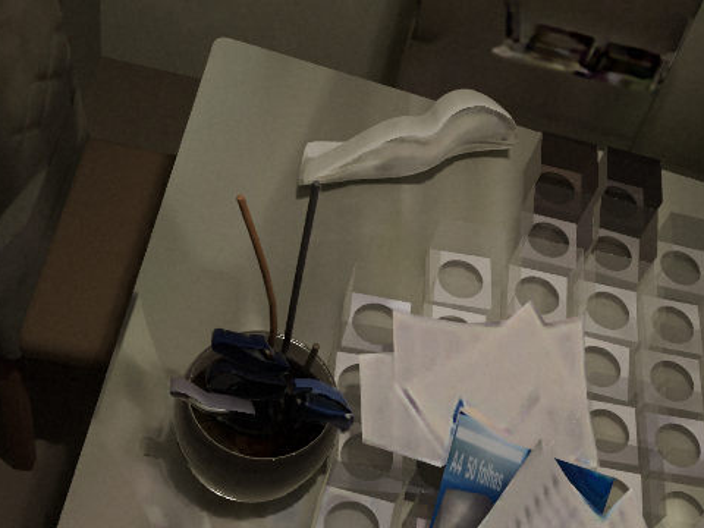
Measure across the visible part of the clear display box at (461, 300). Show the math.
Actual size ≈ 9.9 cm
Endpoints: (427, 294), (500, 307)
Size in the image = √((500 − 427)² + (307 − 294)²) = 74 px
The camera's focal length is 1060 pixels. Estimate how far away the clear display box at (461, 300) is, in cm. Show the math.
Depth = focal length × actual size / size in the image = 1060 × 9.9 / 74 = 141.8 cm
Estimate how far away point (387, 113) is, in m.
1.681
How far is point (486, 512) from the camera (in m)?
1.213
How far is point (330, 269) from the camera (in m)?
1.479
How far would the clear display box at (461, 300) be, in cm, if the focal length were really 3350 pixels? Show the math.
Depth = focal length × actual size / size in the image = 3350 × 9.9 / 74 = 448.2 cm
